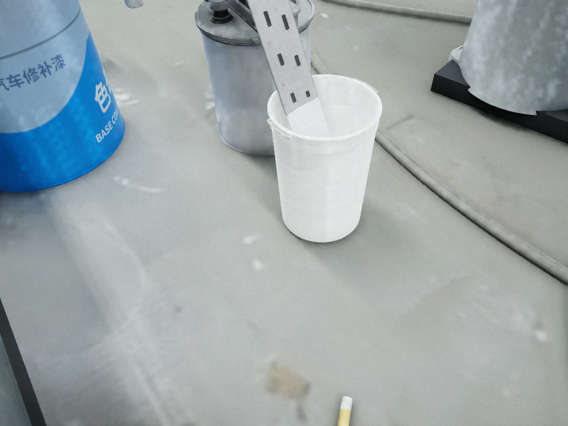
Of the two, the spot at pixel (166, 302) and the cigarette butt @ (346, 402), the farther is the spot at pixel (166, 302).
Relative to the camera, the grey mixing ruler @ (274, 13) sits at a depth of 13.1in.
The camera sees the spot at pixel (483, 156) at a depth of 18.6in.
